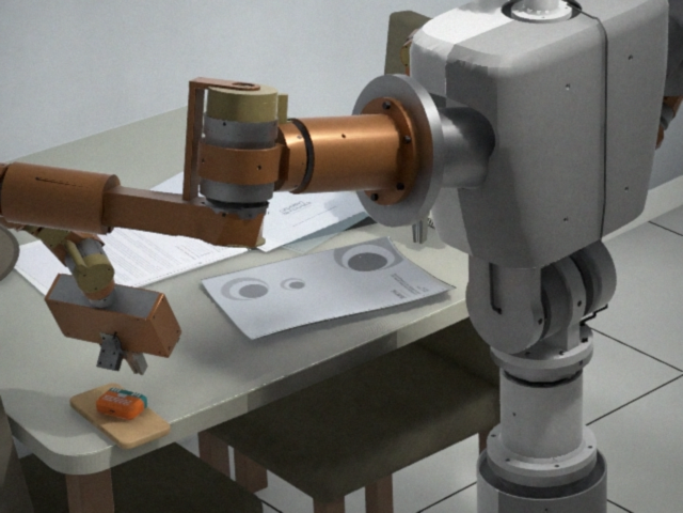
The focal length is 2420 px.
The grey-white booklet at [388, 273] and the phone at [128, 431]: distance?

0.56 meters

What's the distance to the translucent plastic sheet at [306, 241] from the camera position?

3.61 meters

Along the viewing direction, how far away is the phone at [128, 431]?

3.12 meters

